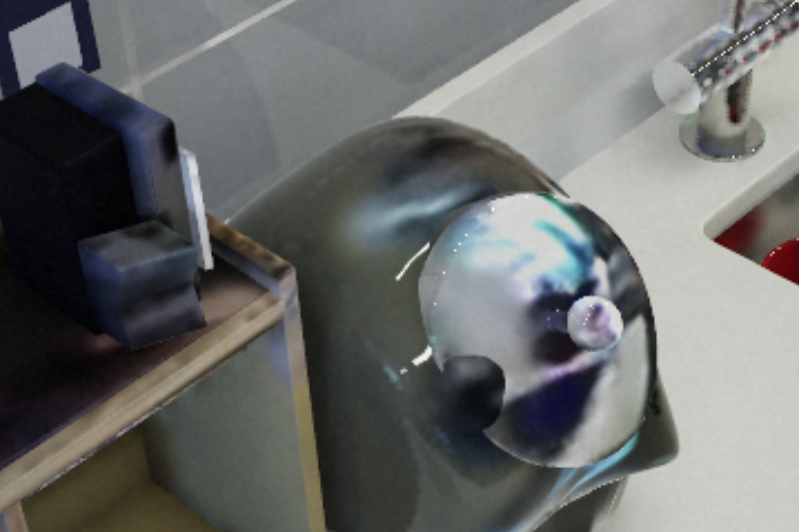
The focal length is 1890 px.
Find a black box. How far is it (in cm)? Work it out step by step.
Pixel: (130, 239)
Opposite edges: (66, 62), (137, 349)
Size in pixels = √((137 - 66)² + (349 - 62)²) = 296 px
True size ≈ 11.2 cm
Distance = focal length · true size / size in pixels = 1890 · 11.2 / 296 = 71.5 cm
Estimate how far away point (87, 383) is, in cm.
70.9
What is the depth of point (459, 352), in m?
0.78
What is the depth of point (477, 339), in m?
0.78
